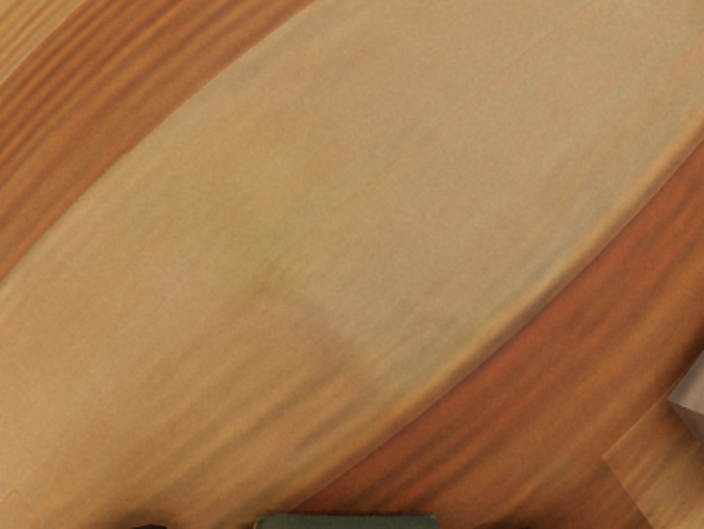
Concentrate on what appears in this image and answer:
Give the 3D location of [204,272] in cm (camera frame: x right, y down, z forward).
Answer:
(-2.2, 0.1, 7.4)

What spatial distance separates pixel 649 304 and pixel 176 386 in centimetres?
7.9

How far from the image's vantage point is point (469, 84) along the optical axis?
0.243ft

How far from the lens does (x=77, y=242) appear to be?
74 mm

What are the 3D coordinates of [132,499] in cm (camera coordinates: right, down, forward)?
(-3.7, 4.1, 7.4)

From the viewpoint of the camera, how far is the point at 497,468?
7.4cm

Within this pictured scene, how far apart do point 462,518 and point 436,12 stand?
0.083 metres

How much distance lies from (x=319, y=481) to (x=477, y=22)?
0.078 metres

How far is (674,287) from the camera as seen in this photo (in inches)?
2.93

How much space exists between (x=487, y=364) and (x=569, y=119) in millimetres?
42

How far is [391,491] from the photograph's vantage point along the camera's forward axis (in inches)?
2.92

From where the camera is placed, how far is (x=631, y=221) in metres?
0.074

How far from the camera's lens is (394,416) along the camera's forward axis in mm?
74

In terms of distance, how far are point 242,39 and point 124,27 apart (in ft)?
0.073

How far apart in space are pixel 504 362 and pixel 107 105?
0.077 m

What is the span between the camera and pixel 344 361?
7.4 centimetres

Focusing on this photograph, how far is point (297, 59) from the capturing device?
7.4 cm

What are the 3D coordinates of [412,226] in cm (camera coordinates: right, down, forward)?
(0.9, -0.6, 7.4)
